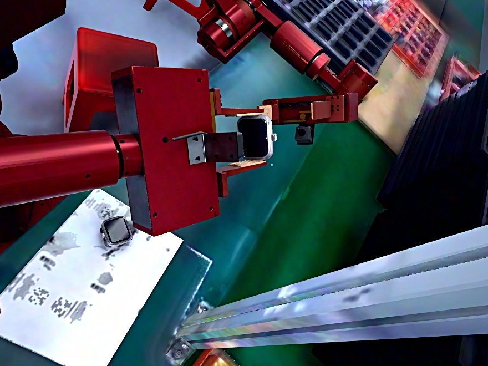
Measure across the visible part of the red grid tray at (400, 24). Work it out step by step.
Physical span ≈ 34.2 cm
Edge pixels: (381, 4), (431, 57)
Span in the image = √((431 − 381)² + (57 − 4)²) = 73 px
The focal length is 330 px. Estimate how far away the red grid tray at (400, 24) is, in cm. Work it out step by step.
Distance from the camera = focal length × physical span ÷ span in the image = 330 × 34.2 ÷ 73 = 154.6 cm
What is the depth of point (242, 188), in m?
0.80
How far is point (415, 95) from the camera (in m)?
1.41
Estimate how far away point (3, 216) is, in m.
0.83
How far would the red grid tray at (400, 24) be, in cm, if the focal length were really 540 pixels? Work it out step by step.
Distance from the camera = focal length × physical span ÷ span in the image = 540 × 34.2 ÷ 73 = 253.0 cm
